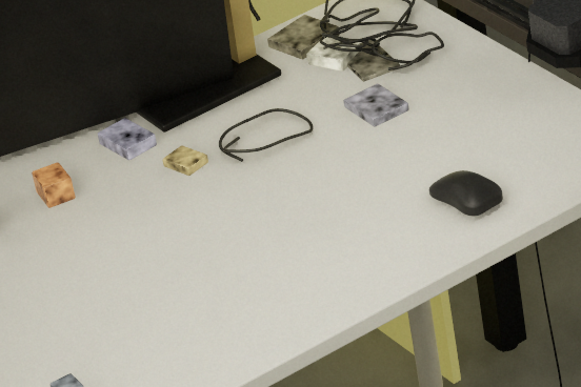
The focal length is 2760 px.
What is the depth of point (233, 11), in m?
3.86
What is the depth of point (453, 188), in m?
3.55
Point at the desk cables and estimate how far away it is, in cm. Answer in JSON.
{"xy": [417, 36], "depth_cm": 391.3}
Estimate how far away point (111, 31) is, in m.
3.75
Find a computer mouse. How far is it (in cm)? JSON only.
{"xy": [463, 188], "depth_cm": 353.8}
